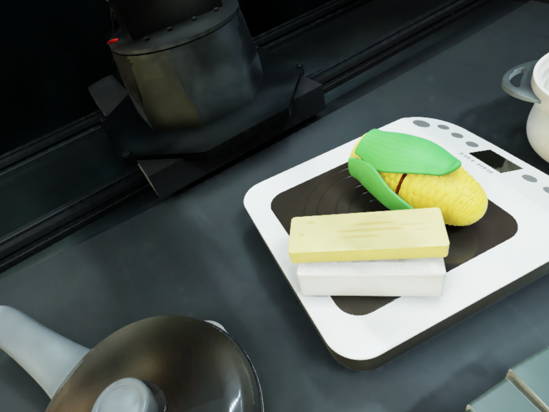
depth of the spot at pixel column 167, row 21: 334 mm
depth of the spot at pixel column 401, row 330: 185 mm
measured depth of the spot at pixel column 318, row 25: 579 mm
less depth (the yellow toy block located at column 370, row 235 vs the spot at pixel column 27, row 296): The yellow toy block located at column 370, row 235
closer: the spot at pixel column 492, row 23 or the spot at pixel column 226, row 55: The spot at pixel column 226, row 55
